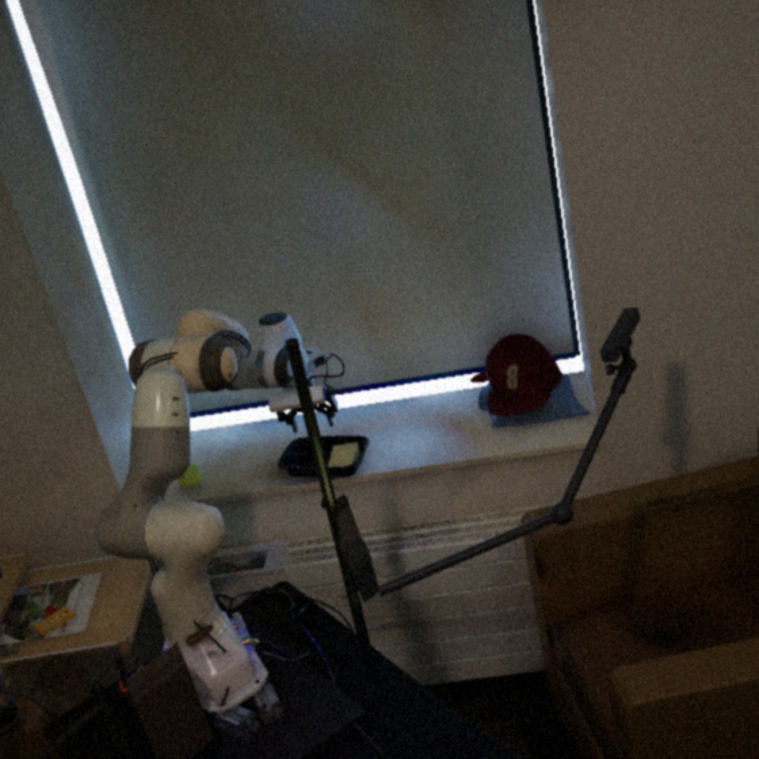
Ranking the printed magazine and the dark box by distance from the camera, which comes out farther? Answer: printed magazine
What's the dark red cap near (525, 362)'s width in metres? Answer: 0.20
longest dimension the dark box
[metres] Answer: 0.20
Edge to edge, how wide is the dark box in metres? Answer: 0.10
